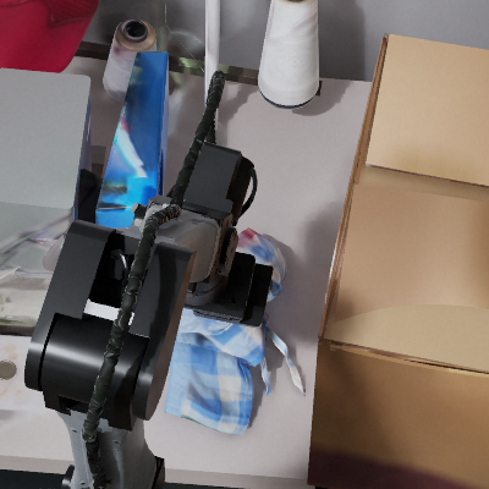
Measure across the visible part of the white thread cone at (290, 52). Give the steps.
Physical span ≈ 6.5 cm
Edges: (262, 52), (318, 52)
Apparent span = 318 − 262 = 56 px
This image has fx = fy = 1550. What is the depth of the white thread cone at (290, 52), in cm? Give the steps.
Distance = focal length × physical span / apparent span = 1550 × 6.5 / 56 = 179.9 cm
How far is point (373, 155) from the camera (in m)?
1.456
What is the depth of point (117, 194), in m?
1.631
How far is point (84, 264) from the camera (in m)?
1.099
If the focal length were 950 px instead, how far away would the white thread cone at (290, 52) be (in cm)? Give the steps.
Distance = focal length × physical span / apparent span = 950 × 6.5 / 56 = 110.3 cm
